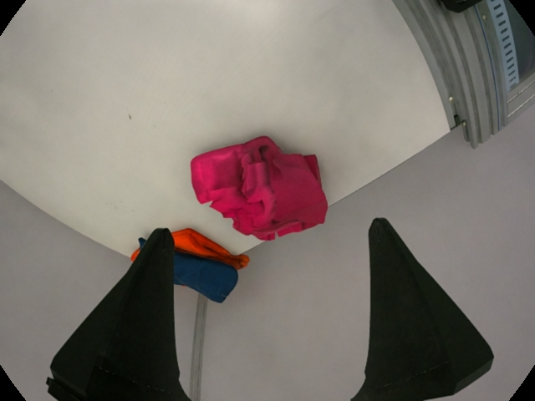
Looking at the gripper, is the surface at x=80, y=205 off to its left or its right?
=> left
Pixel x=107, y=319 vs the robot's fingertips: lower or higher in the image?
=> lower
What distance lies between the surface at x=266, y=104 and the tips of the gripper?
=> about 159 millimetres
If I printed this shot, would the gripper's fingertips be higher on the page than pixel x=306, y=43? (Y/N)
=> N
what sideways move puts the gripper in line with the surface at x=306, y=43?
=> right 32 millimetres
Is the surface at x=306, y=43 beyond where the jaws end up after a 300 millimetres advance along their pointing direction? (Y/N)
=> N
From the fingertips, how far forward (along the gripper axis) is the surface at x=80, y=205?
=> about 196 millimetres
